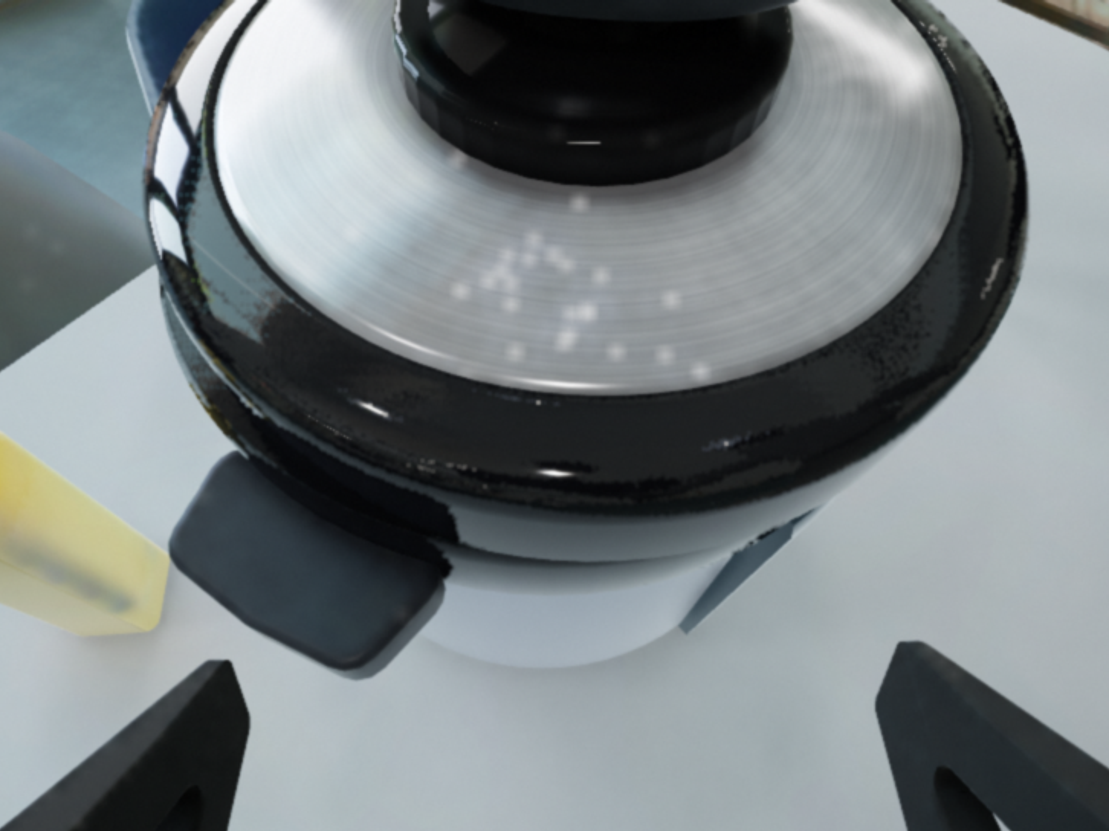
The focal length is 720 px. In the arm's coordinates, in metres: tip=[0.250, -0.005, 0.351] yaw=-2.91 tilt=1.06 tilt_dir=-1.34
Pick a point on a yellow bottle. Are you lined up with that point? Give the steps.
Yellow bottle: pixel (6, 539)
Going straight down, the gripper lands at: (538, 777)
Gap right in the image ≈ -0.196 m
Gap up in the image ≈ 0.072 m
Image right, in the arm's axes = (cos(yaw), sin(yaw)) = (cos(-2.91), sin(-2.91)) = (-0.973, -0.230)
Image up, in the arm's axes = (-sin(yaw), cos(yaw)) = (0.230, -0.973)
Move = gap right × image right + gap up × image up = -0.196 × (-0.973, -0.230) + 0.072 × (0.230, -0.973) = (0.207, -0.025) m
New position = tip + move = (0.250, -0.005) + (0.207, -0.025) = (0.457, -0.030) m
Length of the move = √(0.207² + (-0.025)²) = 0.209 m
Lined up (within 0.02 m)? 0.209 ≥ 0.02, so no
